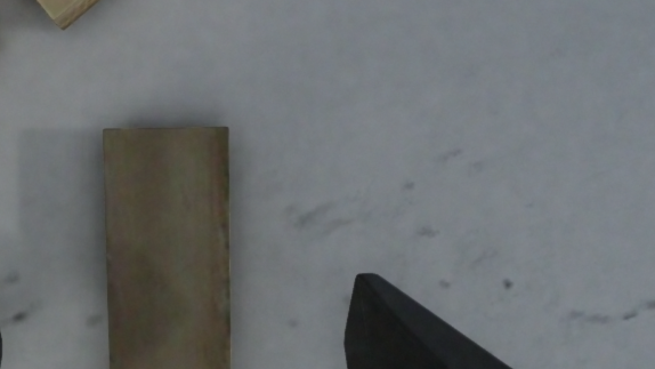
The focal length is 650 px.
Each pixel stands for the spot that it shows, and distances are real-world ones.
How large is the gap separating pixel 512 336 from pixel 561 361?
0.45 inches

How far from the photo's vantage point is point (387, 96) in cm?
13.2

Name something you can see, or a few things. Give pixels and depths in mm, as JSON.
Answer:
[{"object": "brown block", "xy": [162, 258], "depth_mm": 112}]

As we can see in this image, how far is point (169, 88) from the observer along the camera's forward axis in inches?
4.84

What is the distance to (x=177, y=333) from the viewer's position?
0.11 meters

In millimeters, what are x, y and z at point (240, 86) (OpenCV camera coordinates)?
(-17, -19, 126)

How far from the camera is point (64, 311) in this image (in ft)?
0.39

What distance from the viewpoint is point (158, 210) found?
11.1 centimetres

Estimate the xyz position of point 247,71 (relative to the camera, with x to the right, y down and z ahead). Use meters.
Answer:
(-0.016, -0.022, 0.126)

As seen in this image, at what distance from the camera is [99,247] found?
4.77 inches

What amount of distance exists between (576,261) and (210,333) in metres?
0.07

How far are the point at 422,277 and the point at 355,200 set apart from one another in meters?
0.02

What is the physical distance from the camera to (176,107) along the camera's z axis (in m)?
0.12

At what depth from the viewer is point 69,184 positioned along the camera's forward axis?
11.9 centimetres

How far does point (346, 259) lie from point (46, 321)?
61mm
